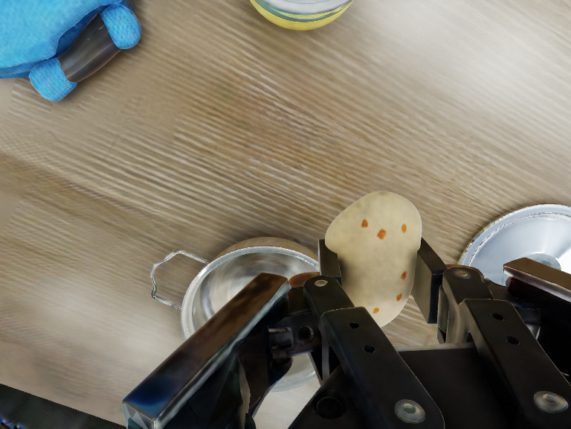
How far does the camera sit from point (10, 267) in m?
0.24

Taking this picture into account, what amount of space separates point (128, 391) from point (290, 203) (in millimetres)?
184

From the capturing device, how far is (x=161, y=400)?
7.5 centimetres

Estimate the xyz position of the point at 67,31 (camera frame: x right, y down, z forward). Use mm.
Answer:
(-106, -89, 185)

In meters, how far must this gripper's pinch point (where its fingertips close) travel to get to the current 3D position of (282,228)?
0.08

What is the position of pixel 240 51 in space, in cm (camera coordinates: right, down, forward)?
(-2.4, -8.6, 20.2)

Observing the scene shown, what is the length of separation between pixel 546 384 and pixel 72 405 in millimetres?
312

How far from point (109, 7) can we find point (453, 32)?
0.17 meters

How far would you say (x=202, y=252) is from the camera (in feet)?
0.79

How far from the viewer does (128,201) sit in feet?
0.75

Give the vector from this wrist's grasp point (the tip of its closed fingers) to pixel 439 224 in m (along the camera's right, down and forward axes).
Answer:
(0.058, -0.011, 0.065)

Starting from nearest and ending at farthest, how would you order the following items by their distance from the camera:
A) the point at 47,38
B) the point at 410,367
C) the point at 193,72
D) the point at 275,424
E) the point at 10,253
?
the point at 410,367, the point at 47,38, the point at 193,72, the point at 10,253, the point at 275,424

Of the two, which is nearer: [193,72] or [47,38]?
[47,38]

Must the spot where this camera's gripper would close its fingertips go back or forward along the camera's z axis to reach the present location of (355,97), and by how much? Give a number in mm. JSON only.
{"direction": "forward", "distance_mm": 41}

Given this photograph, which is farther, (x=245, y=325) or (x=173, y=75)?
(x=173, y=75)

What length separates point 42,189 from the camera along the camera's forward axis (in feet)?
0.74

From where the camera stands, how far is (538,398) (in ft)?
0.23

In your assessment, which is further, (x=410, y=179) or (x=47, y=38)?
(x=410, y=179)

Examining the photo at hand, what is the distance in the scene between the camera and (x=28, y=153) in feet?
0.72

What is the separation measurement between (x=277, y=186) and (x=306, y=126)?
3.8 centimetres

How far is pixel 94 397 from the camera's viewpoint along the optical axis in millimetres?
277

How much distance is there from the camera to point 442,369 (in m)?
0.09

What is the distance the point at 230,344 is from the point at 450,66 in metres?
0.19

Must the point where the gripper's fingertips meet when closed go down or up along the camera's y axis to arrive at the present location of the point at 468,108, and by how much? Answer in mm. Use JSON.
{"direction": "up", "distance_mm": 76}

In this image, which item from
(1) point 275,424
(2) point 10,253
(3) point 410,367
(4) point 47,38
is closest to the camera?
(3) point 410,367

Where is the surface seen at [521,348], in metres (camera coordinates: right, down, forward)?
(0.051, 0.029, 0.082)
